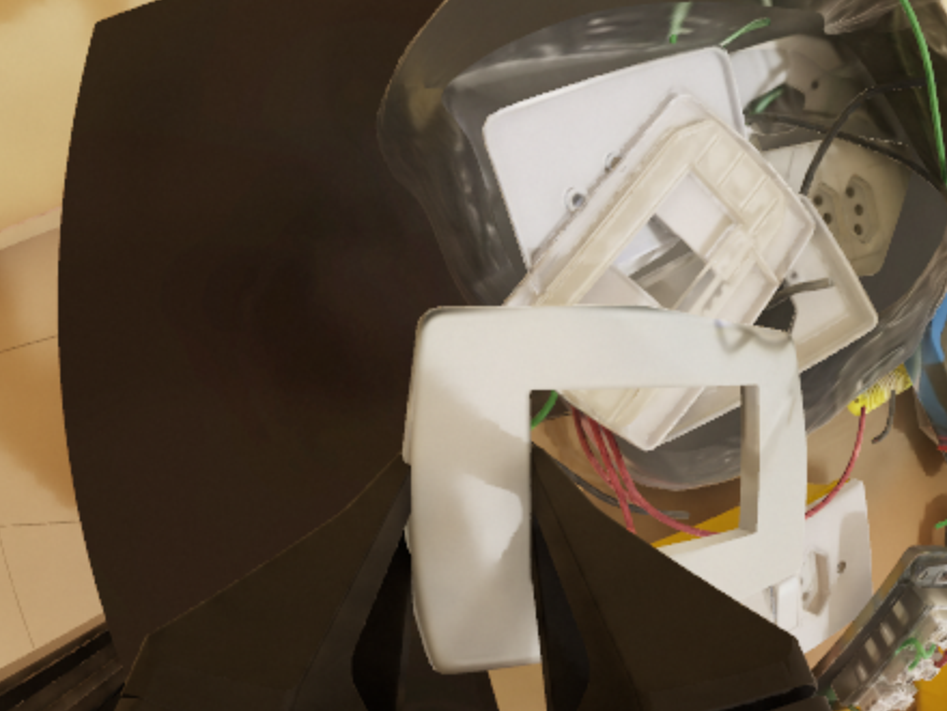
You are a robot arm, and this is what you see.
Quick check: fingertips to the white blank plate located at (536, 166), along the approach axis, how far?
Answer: 9 cm.
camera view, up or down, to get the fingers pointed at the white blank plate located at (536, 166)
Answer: Up.
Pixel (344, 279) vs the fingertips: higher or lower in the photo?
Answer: Higher.
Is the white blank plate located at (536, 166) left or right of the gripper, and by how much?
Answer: 2 cm to the right.
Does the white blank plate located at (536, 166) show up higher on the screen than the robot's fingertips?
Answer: Yes.
